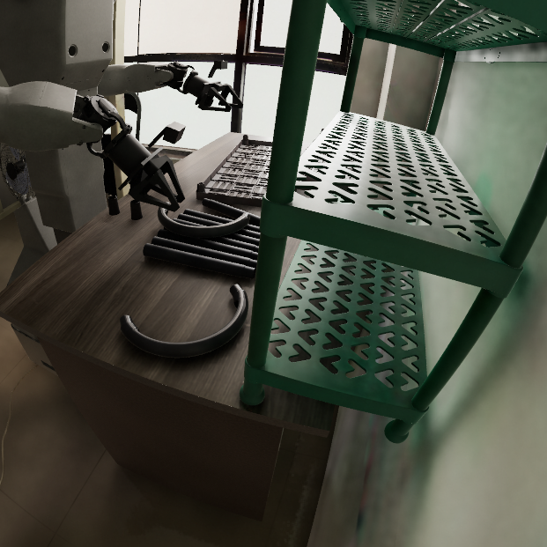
Tell me the distance from the viewpoint to the black curved handle at (241, 224). -> 25.8 inches
Quick one: the long black rod at (225, 269) or the gray perforated shelf panel at (216, 173), which is farther out from the camera? -> The gray perforated shelf panel
depth from camera for the surface at (245, 498) -> 28.6 inches
